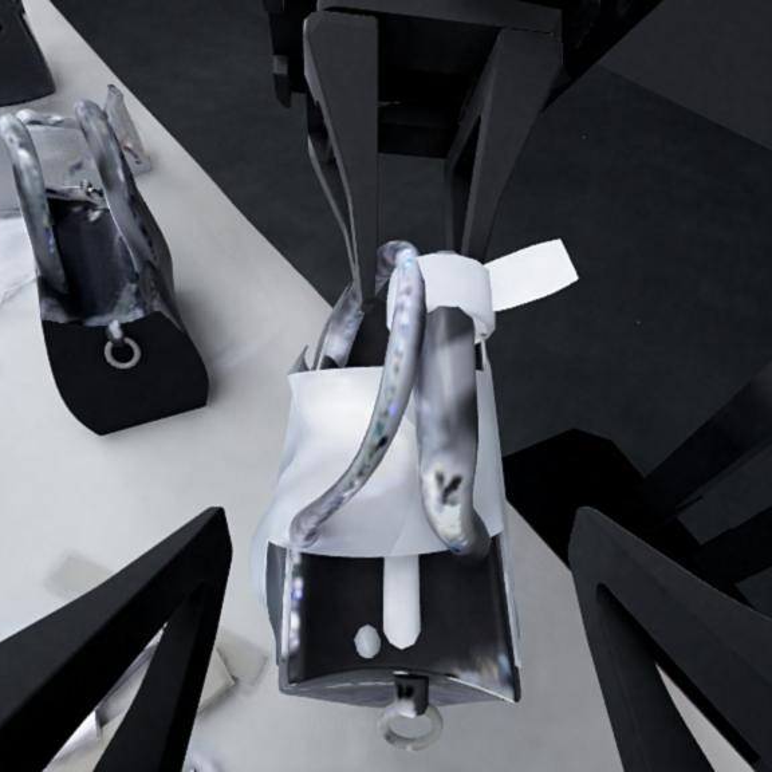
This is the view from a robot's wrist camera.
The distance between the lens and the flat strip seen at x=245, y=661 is 14 in.
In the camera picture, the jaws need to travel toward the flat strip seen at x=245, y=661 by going down.
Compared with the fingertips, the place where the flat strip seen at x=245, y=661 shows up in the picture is lower.
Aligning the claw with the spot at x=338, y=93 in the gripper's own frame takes 1 in left and 3 in up.
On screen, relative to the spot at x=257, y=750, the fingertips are higher.
